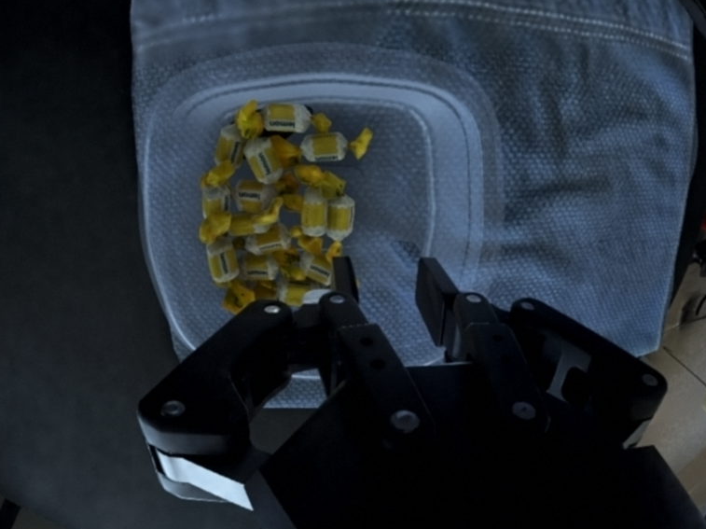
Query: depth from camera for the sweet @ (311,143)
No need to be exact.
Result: 21 centimetres
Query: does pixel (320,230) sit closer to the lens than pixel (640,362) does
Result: No
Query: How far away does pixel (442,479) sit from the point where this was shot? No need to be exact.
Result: 7 centimetres
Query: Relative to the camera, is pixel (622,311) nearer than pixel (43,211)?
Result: No
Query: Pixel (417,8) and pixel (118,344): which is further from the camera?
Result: Pixel (118,344)
